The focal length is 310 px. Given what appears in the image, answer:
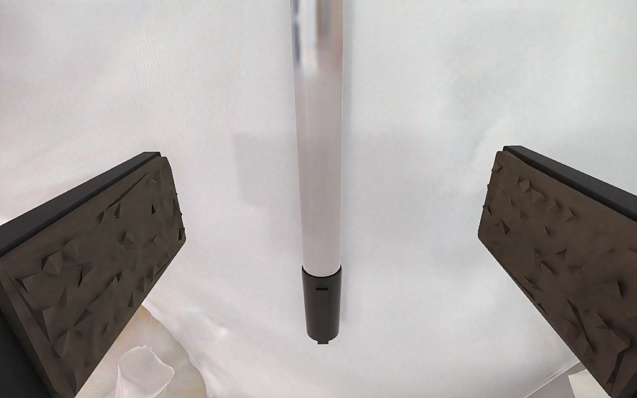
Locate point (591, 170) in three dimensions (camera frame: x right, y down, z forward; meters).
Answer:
(0.099, -0.010, 0.113)

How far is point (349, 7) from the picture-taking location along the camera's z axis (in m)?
0.093

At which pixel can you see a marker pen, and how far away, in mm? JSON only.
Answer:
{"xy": [320, 257], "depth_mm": 114}

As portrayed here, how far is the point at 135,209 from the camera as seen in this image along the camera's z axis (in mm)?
64

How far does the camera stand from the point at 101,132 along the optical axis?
109mm

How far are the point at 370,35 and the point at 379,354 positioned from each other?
13.9cm

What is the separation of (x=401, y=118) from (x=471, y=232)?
0.181ft

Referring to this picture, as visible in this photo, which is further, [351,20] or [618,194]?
[351,20]

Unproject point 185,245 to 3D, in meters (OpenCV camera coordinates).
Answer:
(-0.054, 0.019, 0.128)

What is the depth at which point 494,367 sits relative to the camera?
0.157 m

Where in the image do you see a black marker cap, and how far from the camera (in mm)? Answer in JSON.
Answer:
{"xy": [324, 331], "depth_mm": 126}

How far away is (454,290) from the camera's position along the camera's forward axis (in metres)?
0.137

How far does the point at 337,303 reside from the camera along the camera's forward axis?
12.6 cm

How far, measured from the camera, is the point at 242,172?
0.376 ft

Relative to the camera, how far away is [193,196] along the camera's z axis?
0.389 ft

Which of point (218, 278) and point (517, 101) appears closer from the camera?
point (517, 101)

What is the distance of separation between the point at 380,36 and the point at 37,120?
0.385 ft

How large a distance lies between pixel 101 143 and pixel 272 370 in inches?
5.03

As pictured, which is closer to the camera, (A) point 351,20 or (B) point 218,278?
(A) point 351,20
